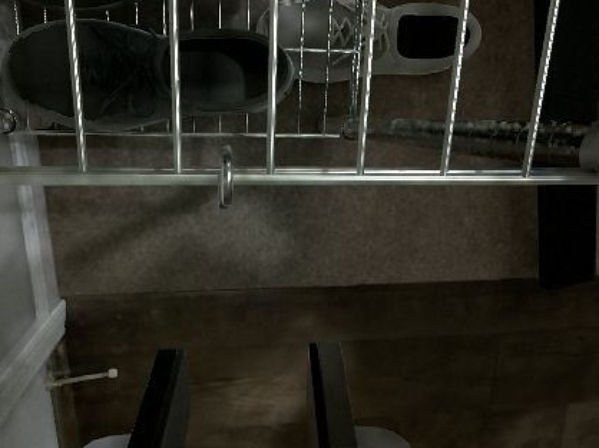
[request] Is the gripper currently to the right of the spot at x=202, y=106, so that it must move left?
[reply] yes
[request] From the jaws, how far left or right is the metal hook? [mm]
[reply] left 8 mm
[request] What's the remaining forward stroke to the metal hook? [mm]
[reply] 53 mm
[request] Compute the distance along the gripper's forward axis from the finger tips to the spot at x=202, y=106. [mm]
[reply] 403 mm
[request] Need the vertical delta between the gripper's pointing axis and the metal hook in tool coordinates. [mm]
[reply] up 31 mm
